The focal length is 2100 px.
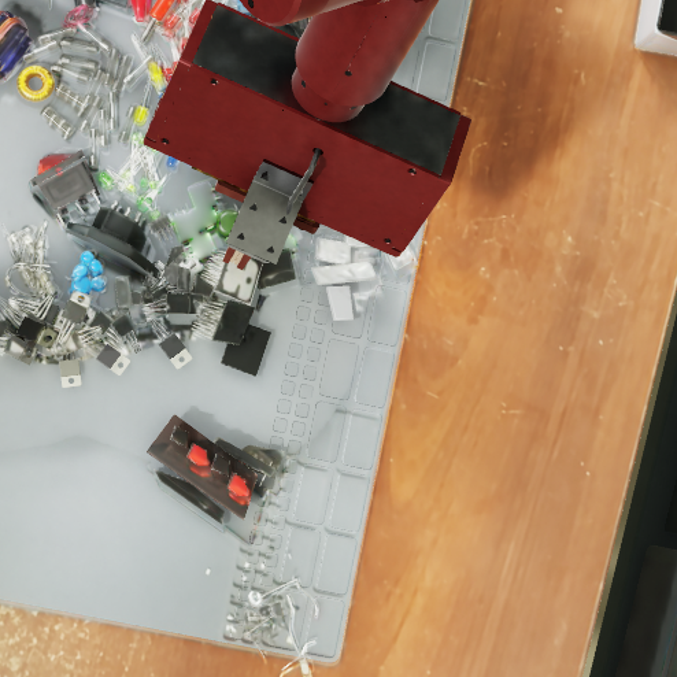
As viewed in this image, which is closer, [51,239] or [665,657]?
[51,239]

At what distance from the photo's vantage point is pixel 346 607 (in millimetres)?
1149

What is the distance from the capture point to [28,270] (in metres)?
1.128

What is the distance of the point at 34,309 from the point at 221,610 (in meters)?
0.192

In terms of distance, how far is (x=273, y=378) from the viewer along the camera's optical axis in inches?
45.19

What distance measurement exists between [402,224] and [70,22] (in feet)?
0.754

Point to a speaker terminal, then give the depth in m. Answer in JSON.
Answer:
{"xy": [207, 459], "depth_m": 1.122}

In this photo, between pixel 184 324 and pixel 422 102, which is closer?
pixel 422 102

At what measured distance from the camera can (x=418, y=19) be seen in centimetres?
92.5

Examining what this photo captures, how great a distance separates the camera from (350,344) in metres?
1.155

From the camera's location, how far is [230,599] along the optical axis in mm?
1141

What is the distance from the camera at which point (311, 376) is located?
3.779 feet

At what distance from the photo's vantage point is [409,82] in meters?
1.165

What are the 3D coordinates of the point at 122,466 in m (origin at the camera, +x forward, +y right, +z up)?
(1.135, -0.117, -0.069)

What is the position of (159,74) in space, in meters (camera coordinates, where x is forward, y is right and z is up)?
(1.139, -0.097, 0.143)

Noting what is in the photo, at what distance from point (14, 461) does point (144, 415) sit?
74 mm

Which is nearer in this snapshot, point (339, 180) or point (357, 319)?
point (339, 180)

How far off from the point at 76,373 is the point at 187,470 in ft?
0.262
